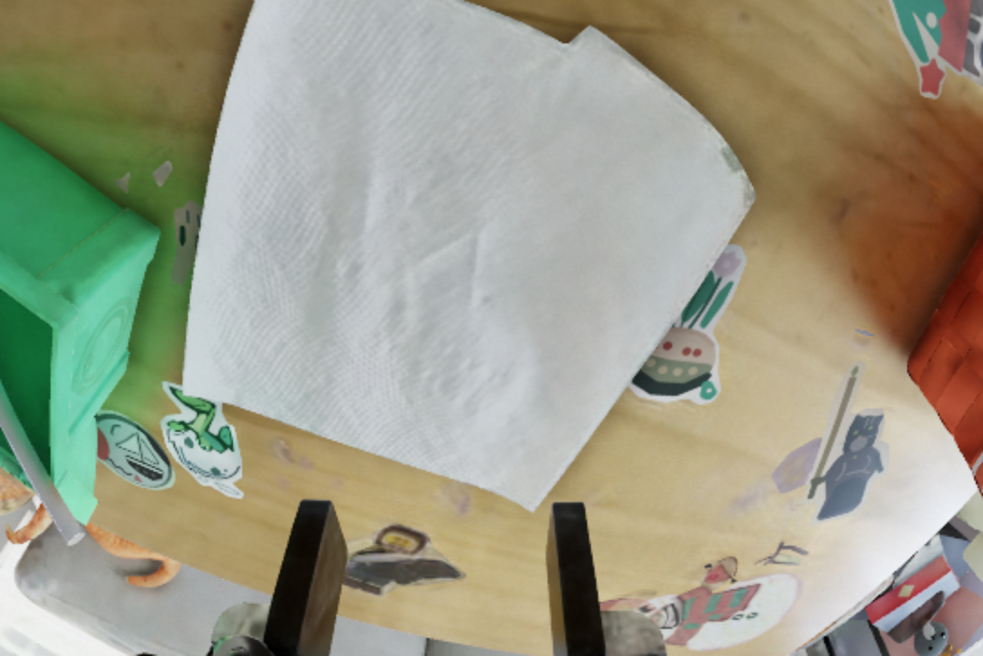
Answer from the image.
Determine if the end effector, advanced 100mm along its pointing direction, would still be short of the white kitchen paper at (371, 149). True or false? false
Which one is closer to the fingertips here, the spot at pixel (555, 414) or the spot at pixel (67, 47)? the spot at pixel (555, 414)
What's the forward offset of the spot at pixel (564, 351) from the fingertips along the tool axis? approximately 59mm
Does the white kitchen paper at (371, 149) lie left or right of the jaws? left
